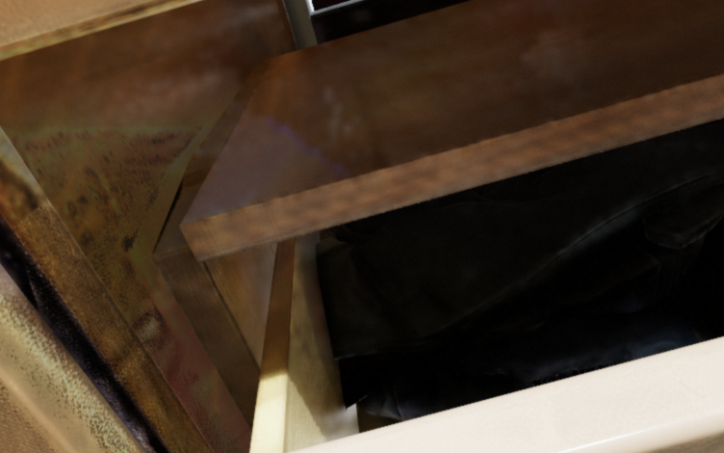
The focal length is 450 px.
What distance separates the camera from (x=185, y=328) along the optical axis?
0.285 meters

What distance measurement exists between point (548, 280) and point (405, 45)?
27.1 cm

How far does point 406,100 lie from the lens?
25.5cm

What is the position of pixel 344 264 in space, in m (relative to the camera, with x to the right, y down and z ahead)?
(-0.013, 0.028, 0.323)

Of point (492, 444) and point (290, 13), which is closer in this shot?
point (492, 444)

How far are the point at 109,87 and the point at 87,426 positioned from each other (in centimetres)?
19.8

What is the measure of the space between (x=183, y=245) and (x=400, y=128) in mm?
112

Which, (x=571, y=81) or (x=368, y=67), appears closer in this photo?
(x=571, y=81)

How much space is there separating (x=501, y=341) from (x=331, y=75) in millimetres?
260

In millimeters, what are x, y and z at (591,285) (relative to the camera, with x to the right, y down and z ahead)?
(136, 35, 264)

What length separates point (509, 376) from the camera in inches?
10.27

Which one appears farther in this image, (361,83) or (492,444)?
(361,83)

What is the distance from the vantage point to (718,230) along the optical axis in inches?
11.15

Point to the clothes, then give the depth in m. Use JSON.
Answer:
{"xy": [592, 235], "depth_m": 0.257}

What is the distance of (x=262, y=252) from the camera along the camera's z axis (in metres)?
0.288

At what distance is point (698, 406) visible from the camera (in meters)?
0.089

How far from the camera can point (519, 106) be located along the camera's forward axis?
0.198 m

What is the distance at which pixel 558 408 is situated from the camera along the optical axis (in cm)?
9.6
